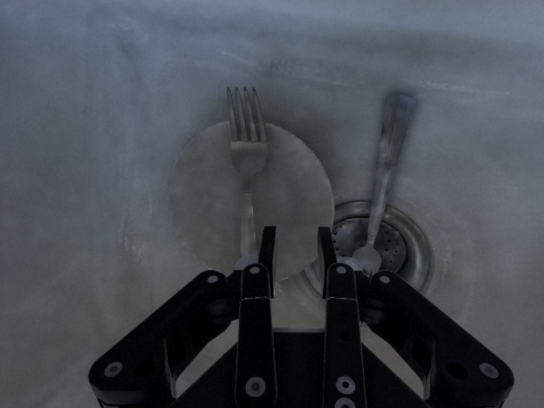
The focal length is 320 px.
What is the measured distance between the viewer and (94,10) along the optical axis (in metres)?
0.241

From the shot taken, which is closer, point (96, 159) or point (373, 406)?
point (373, 406)

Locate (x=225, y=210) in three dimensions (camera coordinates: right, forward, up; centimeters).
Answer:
(-4.2, 29.2, -0.6)

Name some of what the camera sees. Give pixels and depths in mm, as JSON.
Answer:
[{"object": "utensil", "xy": [395, 115], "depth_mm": 230}, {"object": "silver fork", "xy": [243, 157], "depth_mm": 241}]

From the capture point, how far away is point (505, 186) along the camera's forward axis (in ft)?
0.735

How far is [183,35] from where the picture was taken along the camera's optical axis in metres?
0.251

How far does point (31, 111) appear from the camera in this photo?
0.232m

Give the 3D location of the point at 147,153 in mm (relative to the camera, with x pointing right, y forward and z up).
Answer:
(-114, 299, 47)

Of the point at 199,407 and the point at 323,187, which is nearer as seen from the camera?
the point at 199,407

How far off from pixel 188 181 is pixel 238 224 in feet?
0.195

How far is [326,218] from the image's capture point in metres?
0.247

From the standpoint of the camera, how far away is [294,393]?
95 mm

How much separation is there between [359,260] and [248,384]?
220 millimetres

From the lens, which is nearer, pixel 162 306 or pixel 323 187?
pixel 162 306

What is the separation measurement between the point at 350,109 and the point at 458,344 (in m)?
0.184

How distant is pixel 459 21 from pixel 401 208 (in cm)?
14.2

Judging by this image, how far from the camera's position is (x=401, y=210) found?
259 mm

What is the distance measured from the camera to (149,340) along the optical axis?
11.2 cm
